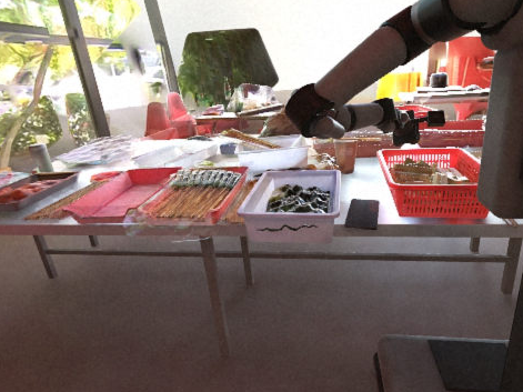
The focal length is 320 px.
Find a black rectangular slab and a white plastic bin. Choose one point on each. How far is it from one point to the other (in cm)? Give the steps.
Black rectangular slab: pixel (366, 219), depth: about 84.2 cm
White plastic bin: pixel (320, 233), depth: about 74.3 cm
Difference across the image: about 14.1 cm
Depth difference = 84.2 - 74.3 = 9.9 cm
Distance = sqrt(difference across the image^2 + depth difference^2) = sqrt(14.1^2 + 9.9^2) = 17.2 cm
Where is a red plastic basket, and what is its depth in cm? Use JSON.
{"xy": [459, 157], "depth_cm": 103.0}
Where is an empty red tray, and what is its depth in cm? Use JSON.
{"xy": [124, 188], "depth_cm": 123.4}
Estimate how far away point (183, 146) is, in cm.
174.3
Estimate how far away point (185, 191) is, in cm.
102.5
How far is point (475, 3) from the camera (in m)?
0.446
